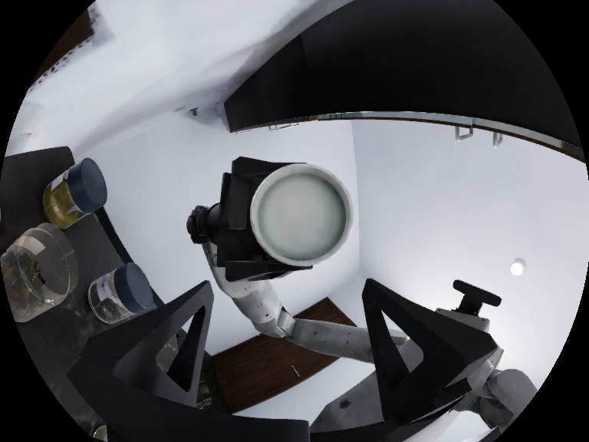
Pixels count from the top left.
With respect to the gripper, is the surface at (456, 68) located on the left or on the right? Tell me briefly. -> Right!
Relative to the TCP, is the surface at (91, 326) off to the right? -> no
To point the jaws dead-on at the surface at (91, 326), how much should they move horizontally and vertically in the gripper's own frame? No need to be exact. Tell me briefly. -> You'd move 32 cm left and 15 cm down.
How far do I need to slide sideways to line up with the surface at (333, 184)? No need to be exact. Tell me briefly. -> Best guess: 4 cm right.
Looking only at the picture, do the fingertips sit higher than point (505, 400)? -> Yes.
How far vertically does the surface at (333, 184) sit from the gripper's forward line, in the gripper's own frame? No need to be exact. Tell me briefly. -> Looks like 4 cm up.
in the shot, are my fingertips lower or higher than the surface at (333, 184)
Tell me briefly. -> The fingertips are lower in the shot.
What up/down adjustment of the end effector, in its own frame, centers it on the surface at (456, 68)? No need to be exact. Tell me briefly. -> That's 23 cm up, gripper frame.
